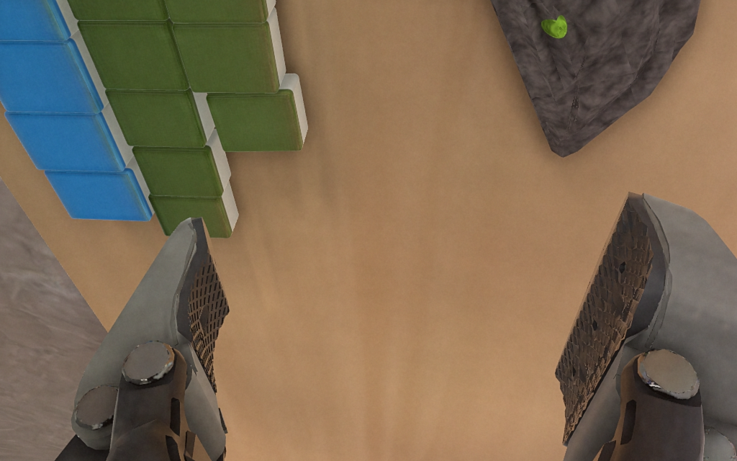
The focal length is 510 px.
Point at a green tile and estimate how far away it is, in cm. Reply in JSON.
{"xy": [150, 55], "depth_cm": 19.9}
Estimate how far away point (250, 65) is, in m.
0.198
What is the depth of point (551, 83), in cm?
19.4
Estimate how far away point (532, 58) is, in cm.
19.0
